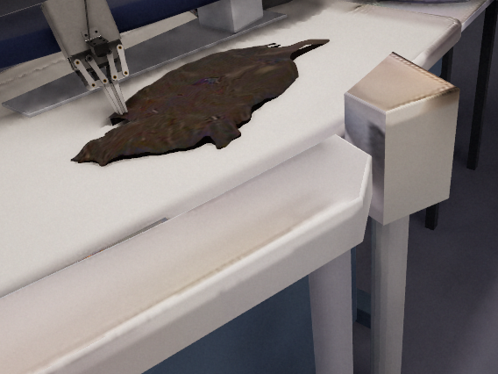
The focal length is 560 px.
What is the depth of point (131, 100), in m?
1.00
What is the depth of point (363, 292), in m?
1.48
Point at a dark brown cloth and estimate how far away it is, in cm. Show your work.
Position in the image: (244, 82)
Endpoints: (75, 155), (297, 70)
Size in the image = sqrt((297 - 75)^2 + (155 - 70)^2) = 238 px
True size ≈ 42.5 cm
Depth = focal length * true size / size in the image = 560 * 42.5 / 238 = 100.0 cm
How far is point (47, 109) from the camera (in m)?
1.02
